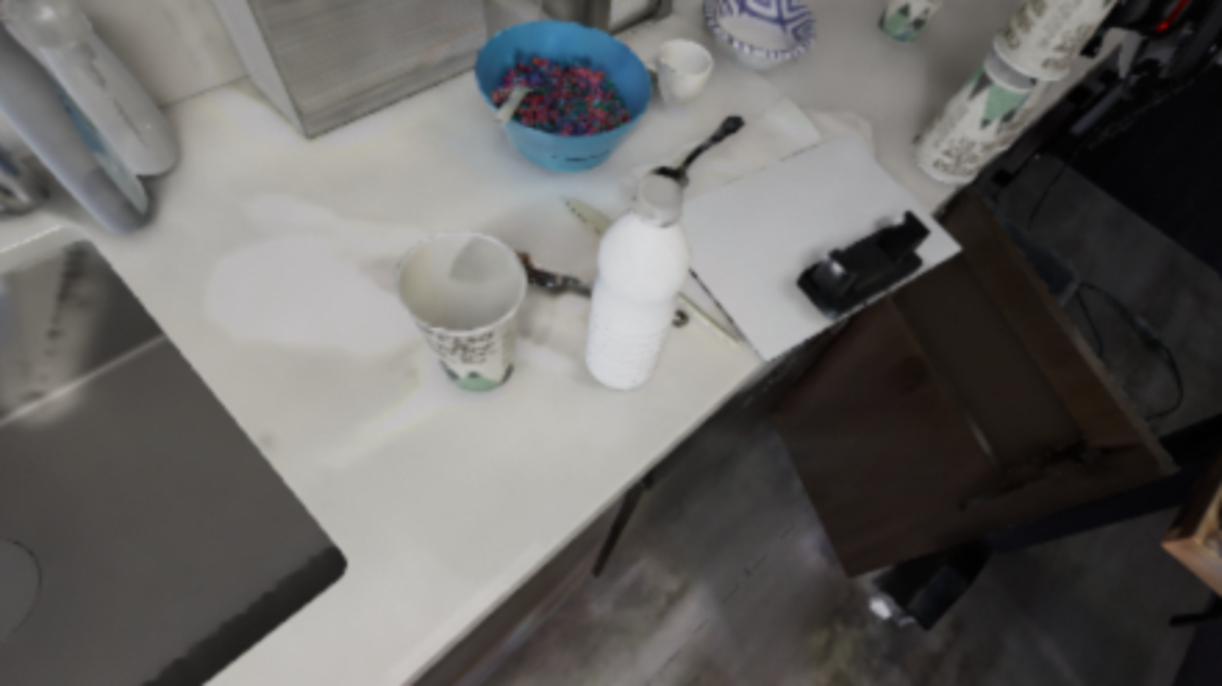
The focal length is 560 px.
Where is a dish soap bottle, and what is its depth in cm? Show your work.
Location: (15, 84)
Edges: (3, 116), (52, 72)
Span in the image = √((52 − 3)² + (116 − 72)²) = 66 px
Real span ≈ 4.7 cm
Depth = focal length × real span / span in the image = 560 × 4.7 / 66 = 39.9 cm
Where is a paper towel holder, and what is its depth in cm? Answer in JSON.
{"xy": [279, 12], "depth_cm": 46.9}
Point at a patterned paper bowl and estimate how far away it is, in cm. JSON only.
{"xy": [776, 31], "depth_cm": 75.8}
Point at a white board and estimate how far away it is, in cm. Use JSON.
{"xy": [837, 204], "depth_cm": 63.4}
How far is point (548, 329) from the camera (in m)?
0.519
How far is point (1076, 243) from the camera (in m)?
2.004
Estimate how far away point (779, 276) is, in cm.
58.0
